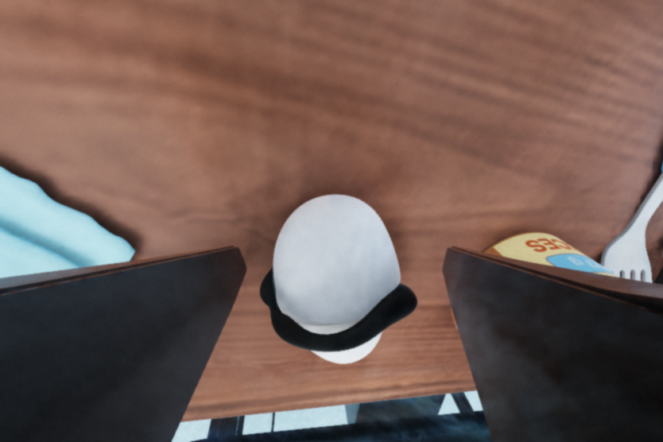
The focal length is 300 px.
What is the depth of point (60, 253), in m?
0.090
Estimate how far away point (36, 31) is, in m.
0.072
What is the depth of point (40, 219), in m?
0.085
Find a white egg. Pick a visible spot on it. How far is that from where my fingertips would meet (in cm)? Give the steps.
Where the fingertips would meet: pixel (343, 257), depth ≈ 10.1 cm
White egg: pixel (348, 250), depth ≈ 7.6 cm
Ahead = object depth - fingertip depth = 7.6 - 10.1 = -2.5 cm
Right of the fingertips ≈ 0.3 cm
Down from the fingertips ≈ -0.6 cm
Distance = √(ahead² + right² + down²) = √((-2.5)² + 0.3² + (-0.6)²) = 2.6 cm
